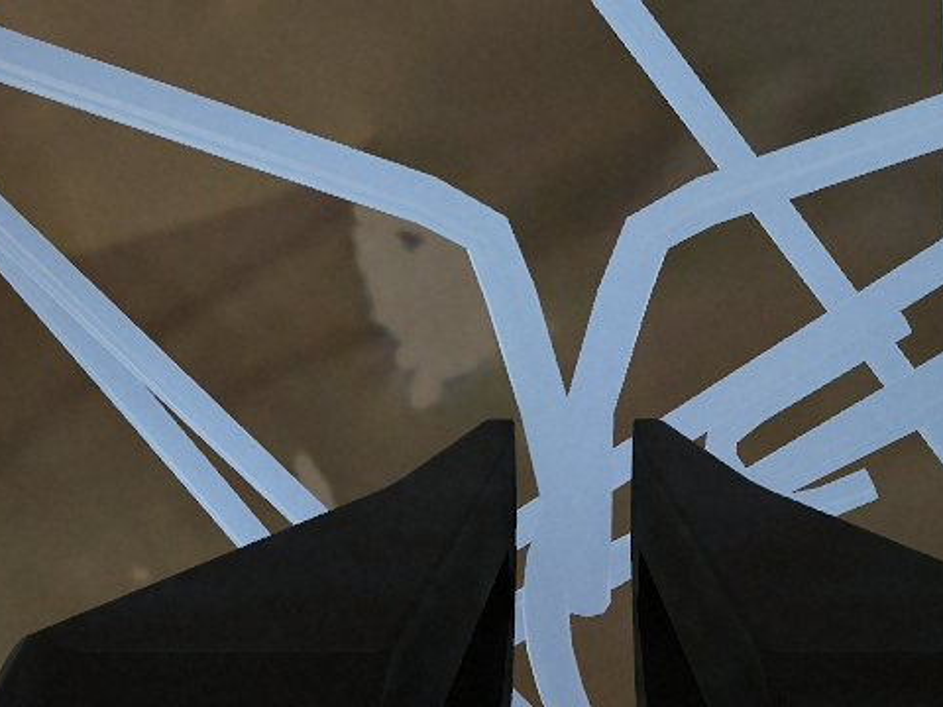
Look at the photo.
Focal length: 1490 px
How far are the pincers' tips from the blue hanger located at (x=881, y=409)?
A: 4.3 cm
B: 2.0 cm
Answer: A
